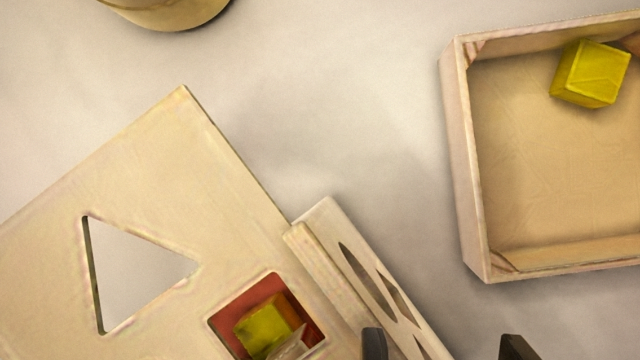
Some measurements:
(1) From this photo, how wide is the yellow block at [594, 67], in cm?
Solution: ~3.9 cm
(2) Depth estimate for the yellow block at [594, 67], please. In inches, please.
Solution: ~11.1 in
